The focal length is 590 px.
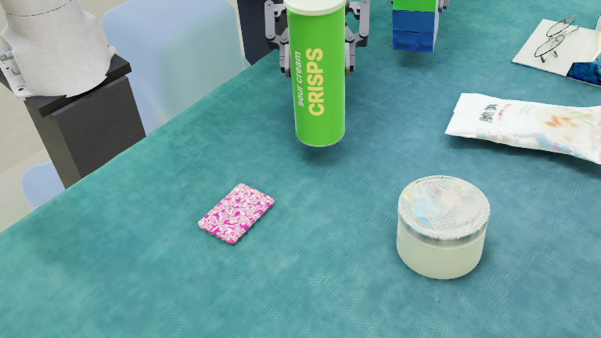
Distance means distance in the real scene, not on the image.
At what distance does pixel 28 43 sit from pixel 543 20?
0.869 m

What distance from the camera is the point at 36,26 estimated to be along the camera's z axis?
2.907ft

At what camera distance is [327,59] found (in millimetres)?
687

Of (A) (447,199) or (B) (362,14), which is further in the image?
(B) (362,14)

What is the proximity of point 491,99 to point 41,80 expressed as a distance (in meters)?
0.695

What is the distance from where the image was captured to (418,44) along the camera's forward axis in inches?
36.39

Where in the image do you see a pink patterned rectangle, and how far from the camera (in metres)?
(227,223), 0.743 metres

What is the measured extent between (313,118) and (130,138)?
1.524ft

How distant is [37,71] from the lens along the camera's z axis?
931 mm

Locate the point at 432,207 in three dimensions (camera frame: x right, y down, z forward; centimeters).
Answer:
(14.7, 4.3, 66.0)

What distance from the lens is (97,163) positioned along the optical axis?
1051mm

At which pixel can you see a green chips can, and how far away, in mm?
(311, 105), 736 mm

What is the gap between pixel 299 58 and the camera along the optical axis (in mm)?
693

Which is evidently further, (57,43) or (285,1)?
(57,43)

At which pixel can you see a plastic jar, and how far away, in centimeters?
[428, 264], 65.8 centimeters

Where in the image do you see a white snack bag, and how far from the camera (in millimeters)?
[546,127], 779 millimeters

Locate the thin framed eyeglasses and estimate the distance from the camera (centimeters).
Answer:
(548, 42), 97.0 centimeters

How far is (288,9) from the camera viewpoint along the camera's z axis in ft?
2.172

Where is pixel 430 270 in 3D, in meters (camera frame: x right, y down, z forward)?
(0.146, 0.114, 0.663)

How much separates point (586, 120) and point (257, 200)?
0.449 meters

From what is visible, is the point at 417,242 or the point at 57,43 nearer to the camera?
the point at 417,242

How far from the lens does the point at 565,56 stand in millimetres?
970
